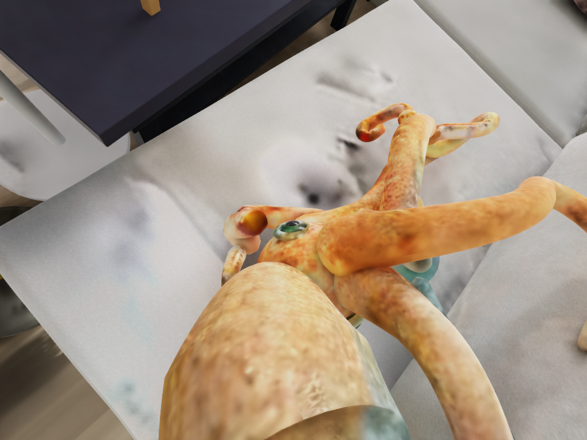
> How much is the distance from the orange octopus @ 255,378 to the spot at 320,146?
about 45.2 cm
> Which has more distance from the camera: the spot at 281,284 or the orange octopus @ 255,378?
the spot at 281,284
> How far away from the viewer does the spot at 312,348 sit?
about 18.9 cm
> Let me know whether the spot at 391,255 is farther from the camera than 40 cm. Yes or no?
no
> Estimate how far from the lens the spot at 399,381 is.
about 42.8 cm
> distance from camera to the spot at 320,146?
about 55.3 cm
> How much distance separates the camera from the spot at 15,323?
about 69.1 cm
